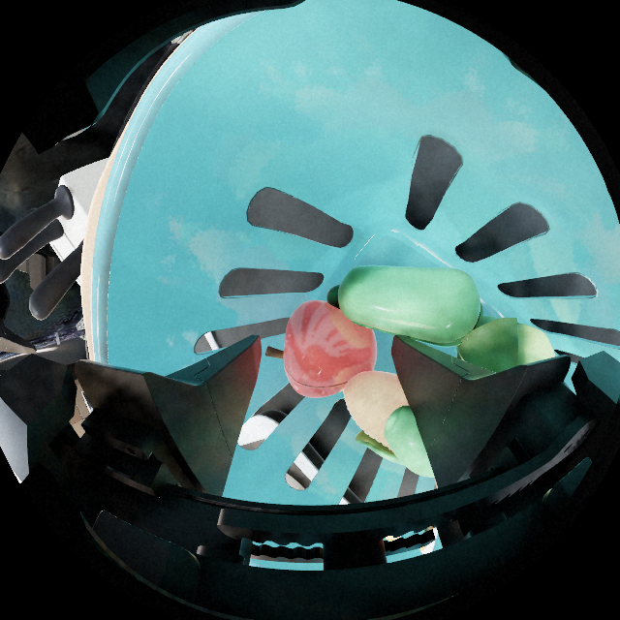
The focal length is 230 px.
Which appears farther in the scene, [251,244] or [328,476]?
[328,476]

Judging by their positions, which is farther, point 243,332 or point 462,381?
point 243,332

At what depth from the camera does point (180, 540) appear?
0.023 m

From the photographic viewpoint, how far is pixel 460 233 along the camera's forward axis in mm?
84

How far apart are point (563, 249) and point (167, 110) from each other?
0.351 feet

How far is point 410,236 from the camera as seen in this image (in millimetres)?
125

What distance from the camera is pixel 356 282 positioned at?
4.49 inches

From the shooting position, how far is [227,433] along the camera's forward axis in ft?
0.223

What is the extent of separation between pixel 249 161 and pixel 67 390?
71 millimetres

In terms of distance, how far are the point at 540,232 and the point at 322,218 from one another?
0.495 feet

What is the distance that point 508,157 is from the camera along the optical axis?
0.102ft

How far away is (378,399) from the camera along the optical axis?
95 mm

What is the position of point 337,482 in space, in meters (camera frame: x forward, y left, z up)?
(0.100, -0.015, -0.092)

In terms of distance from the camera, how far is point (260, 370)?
13.3 centimetres

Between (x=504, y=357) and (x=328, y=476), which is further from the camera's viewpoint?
(x=328, y=476)

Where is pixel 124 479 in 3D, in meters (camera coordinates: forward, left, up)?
(0.030, 0.041, -0.037)

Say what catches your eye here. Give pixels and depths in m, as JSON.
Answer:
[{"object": "beige toy produce", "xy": [366, 389], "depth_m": 0.100}, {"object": "knife", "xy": [53, 284], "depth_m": 0.057}, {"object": "green cucumber", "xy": [418, 297], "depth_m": 0.097}, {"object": "red fruit", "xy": [317, 324], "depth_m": 0.113}, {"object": "dark handle", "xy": [66, 208], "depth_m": 0.065}]

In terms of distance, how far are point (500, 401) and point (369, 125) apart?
0.083 metres
